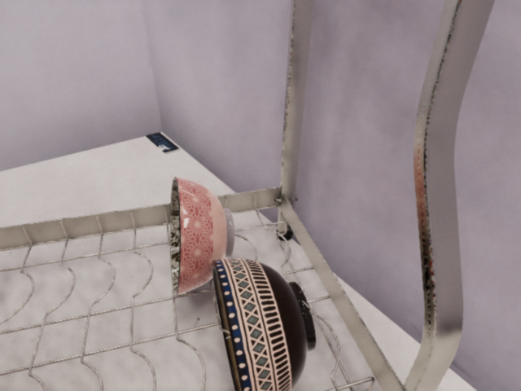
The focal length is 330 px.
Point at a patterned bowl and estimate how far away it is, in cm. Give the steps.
Position in the image: (212, 237)
Opposite edges: (202, 185), (202, 284)
Apparent size = 284 − 185 = 99 px
True size ≈ 9.5 cm
Depth = focal length × true size / apparent size = 330 × 9.5 / 99 = 31.7 cm
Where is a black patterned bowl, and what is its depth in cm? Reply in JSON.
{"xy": [264, 332], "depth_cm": 20.4}
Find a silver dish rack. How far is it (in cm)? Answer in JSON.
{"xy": [443, 98], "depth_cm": 17.0}
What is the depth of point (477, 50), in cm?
16.1
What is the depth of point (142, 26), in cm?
73.9
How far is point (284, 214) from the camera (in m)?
0.435
